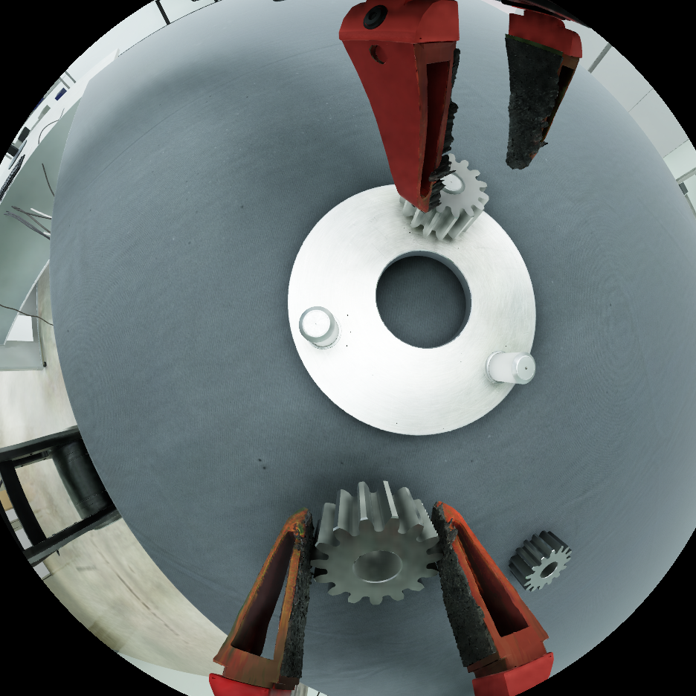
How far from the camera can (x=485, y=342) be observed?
0.127m

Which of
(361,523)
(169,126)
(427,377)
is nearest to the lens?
(361,523)

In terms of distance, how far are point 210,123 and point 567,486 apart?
39.1 cm

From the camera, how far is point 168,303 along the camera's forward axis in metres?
0.139

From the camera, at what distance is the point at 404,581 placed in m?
0.064

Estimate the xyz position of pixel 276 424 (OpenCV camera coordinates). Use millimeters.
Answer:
(-38, 40, 135)

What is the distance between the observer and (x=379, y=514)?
74 millimetres

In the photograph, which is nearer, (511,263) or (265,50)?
(511,263)

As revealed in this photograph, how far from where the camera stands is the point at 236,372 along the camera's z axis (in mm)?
136

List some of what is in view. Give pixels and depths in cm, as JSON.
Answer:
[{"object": "silver carrier plate", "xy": [363, 347], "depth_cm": 12.8}, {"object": "steel gear", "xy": [394, 555], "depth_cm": 7.4}]

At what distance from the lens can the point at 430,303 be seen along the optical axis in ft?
0.448

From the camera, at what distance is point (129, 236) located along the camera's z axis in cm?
14.2

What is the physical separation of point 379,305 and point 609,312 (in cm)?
18.1

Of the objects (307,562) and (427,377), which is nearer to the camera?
(307,562)

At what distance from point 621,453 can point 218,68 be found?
0.533 m

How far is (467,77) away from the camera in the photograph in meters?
0.146

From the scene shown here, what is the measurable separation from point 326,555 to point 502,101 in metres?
0.335

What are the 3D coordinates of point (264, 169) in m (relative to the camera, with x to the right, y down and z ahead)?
(-0.055, -0.115, 0.142)
